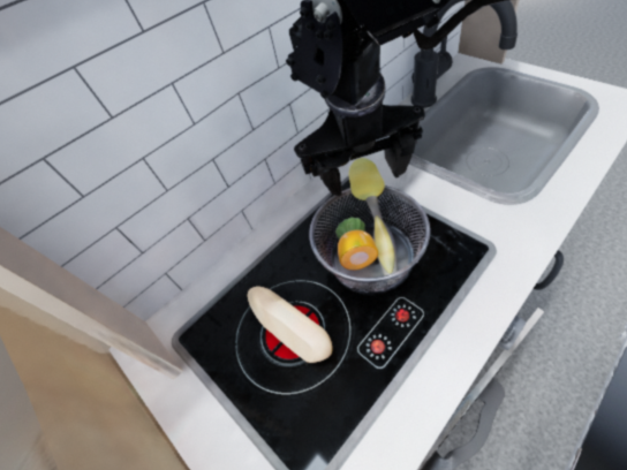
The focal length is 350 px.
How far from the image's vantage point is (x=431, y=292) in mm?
324

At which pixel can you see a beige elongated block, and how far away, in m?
(317, 346), 0.284 m

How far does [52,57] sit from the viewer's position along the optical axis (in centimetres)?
22.3

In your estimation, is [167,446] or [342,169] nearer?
[167,446]

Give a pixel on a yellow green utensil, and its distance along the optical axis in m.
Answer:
[367,181], 0.332 m

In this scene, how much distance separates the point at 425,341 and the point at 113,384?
0.267m

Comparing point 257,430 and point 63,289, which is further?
point 257,430

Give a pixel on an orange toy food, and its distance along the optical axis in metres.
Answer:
(356, 240), 0.329 metres

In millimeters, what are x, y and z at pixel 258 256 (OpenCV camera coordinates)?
(-57, 23, 395)

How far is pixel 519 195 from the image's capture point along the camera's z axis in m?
0.365

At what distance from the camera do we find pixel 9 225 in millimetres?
251

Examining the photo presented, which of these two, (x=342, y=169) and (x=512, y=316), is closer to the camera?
(x=512, y=316)

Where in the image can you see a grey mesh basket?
(374,273)

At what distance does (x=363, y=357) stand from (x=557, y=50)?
206.2 centimetres

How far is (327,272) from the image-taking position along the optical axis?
360 mm

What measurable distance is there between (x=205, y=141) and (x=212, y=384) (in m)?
0.213

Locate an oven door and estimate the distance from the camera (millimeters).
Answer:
[488, 393], 398 millimeters

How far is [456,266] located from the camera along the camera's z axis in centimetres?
33.4

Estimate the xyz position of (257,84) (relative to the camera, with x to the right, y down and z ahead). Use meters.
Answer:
(-0.049, -0.138, 0.329)

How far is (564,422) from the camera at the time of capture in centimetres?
78.3

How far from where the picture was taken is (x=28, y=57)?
216mm

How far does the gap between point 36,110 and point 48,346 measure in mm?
165
